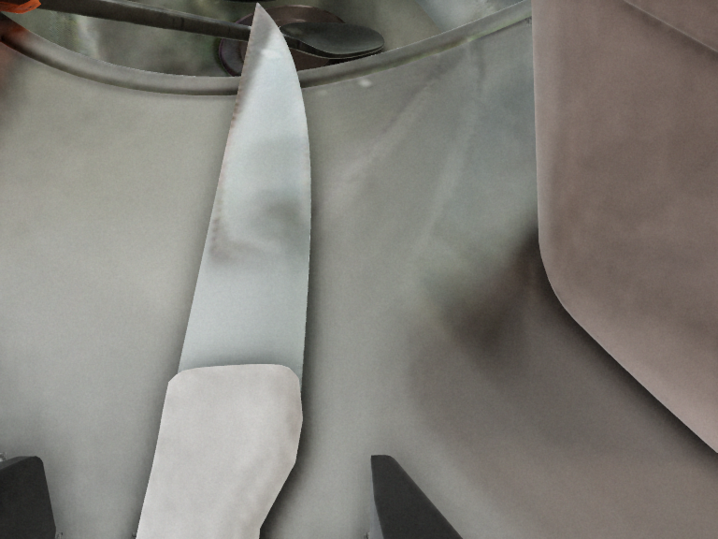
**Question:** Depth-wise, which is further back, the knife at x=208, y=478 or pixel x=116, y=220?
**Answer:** Pixel x=116, y=220 is the more distant one.

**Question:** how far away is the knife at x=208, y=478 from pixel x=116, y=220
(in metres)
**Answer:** It's about 0.072 metres.

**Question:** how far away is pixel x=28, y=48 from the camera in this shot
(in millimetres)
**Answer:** Maybe 160 millimetres.

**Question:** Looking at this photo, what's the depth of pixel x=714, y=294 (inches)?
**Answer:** 2.5 inches or so.

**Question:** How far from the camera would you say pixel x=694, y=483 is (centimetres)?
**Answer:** 9.3 centimetres.

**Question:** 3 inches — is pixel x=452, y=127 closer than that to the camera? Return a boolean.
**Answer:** false

